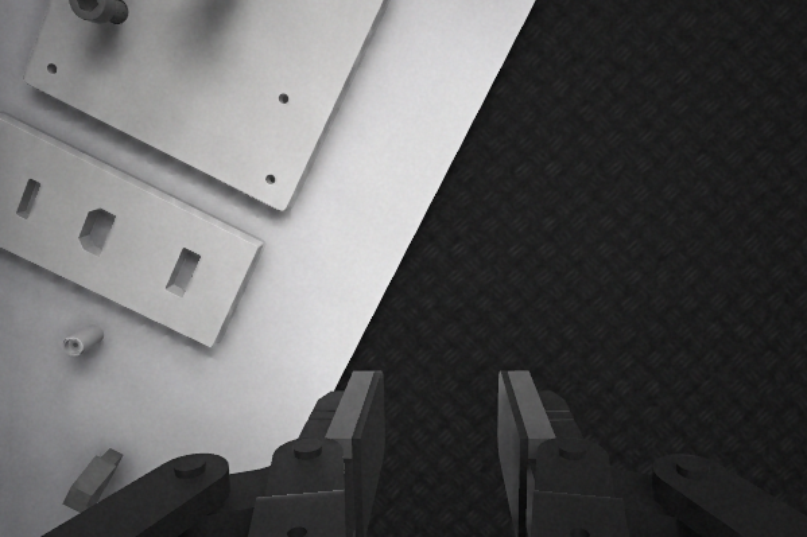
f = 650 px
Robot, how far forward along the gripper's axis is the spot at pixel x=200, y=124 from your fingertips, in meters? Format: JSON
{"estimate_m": 0.111}
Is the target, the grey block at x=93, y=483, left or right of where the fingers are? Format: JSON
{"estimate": "left"}
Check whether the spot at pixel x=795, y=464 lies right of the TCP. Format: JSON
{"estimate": true}
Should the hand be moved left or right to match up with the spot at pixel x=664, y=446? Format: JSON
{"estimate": "right"}
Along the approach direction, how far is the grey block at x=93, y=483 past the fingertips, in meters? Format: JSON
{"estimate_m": 0.098}
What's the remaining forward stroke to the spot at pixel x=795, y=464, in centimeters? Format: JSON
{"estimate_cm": 12.7}
